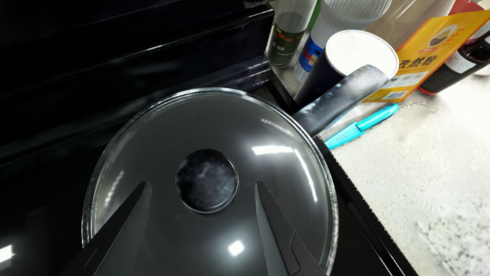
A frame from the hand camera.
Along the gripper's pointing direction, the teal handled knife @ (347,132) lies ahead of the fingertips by 176 mm.
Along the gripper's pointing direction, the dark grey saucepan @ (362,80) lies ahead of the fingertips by 104 mm.
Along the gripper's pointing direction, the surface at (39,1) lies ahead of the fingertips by 100 mm.
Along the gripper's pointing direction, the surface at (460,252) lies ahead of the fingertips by 20 mm.
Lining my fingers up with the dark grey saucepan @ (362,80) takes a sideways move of 149 mm to the right.
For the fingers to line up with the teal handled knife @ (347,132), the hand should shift 226 mm to the right.
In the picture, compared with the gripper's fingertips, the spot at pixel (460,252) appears lower.
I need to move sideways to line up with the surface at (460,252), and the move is 338 mm to the right.
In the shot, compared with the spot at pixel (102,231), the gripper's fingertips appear higher.
